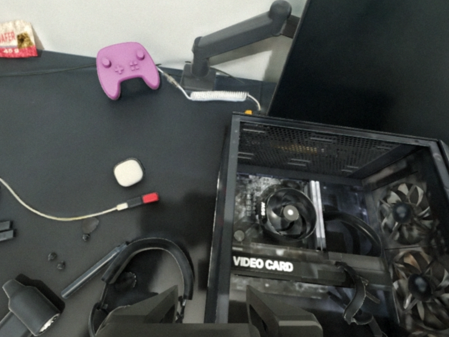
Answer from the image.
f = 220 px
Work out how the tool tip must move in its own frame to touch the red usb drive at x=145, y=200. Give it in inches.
left by 6; up by 1; forward by 11
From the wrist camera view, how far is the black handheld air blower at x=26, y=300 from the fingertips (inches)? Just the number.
15
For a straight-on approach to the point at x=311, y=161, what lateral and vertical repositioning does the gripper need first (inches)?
right by 8; up by 4
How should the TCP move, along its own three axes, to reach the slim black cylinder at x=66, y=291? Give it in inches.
left by 10; down by 5; forward by 8
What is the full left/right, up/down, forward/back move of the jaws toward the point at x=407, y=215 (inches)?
right by 14; up by 0; forward by 8
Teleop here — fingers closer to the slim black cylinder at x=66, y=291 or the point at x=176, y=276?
point at x=176, y=276
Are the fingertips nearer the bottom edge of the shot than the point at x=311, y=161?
yes
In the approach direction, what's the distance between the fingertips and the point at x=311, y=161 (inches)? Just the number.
12
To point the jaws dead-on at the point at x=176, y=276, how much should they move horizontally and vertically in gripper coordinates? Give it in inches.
left by 3; down by 5
